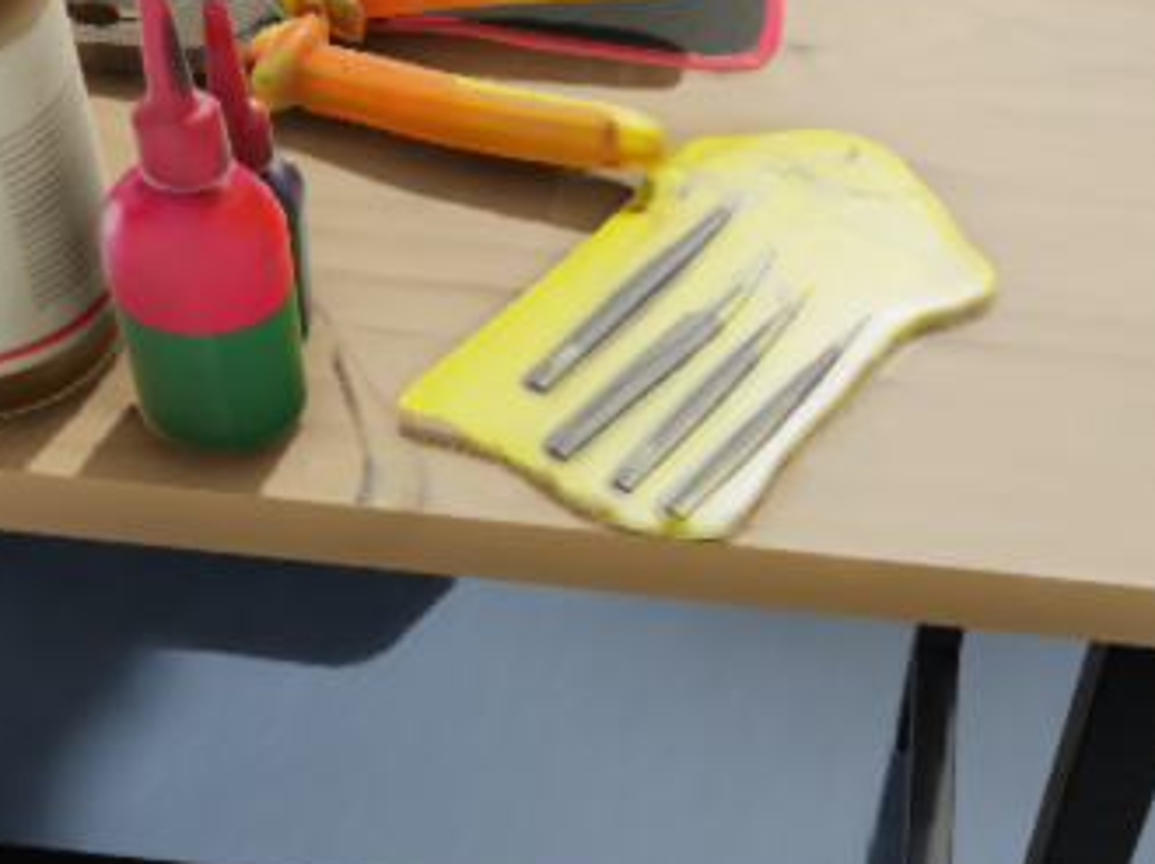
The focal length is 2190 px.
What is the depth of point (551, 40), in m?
0.729
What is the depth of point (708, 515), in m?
0.600
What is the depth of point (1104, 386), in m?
0.650
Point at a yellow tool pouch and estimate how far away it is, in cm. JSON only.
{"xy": [719, 232], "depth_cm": 67.3}
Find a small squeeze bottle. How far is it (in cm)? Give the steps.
Position in the image: (218, 306)
Opposite edges: (98, 229), (269, 189)
Size in the image = sqrt((269 - 98)^2 + (229 - 189)^2) = 176 px
Real size ≈ 4.4 cm
Depth = focal length * real size / size in the image = 2190 * 4.4 / 176 = 54.8 cm
